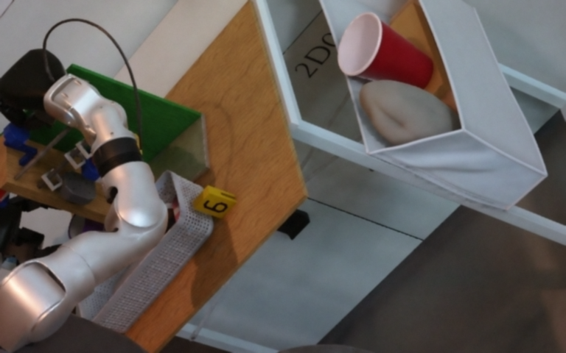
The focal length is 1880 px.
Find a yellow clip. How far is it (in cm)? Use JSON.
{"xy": [213, 198], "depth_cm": 250.5}
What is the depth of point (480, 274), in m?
3.268
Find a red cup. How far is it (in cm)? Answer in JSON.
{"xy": [380, 54], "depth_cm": 263.9}
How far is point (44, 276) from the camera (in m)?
2.226
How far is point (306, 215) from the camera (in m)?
3.255
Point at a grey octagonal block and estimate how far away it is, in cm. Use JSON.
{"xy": [74, 190], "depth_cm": 260.9}
